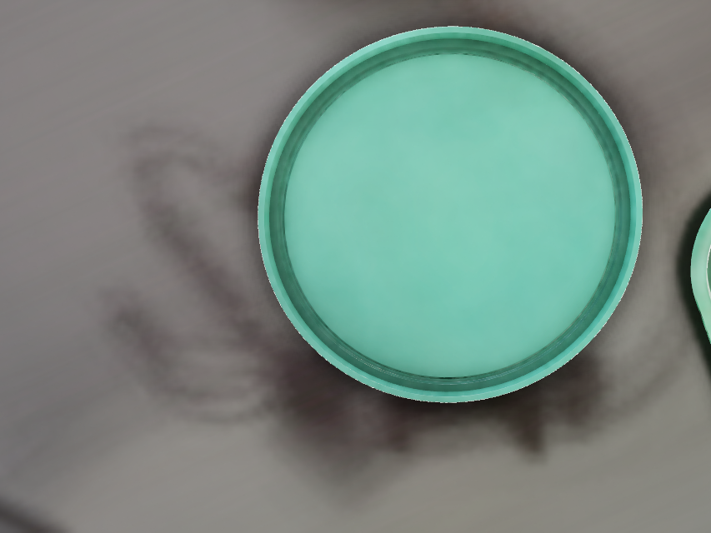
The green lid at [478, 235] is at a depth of 218 mm.
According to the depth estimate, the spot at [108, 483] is 226 mm from the camera.
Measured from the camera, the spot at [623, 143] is 213 mm away.
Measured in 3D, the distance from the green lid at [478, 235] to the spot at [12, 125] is 111 mm.
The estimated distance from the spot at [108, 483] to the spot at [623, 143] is 144 mm.
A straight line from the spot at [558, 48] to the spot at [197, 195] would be 90 mm long.
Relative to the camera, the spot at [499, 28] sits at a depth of 217 mm.
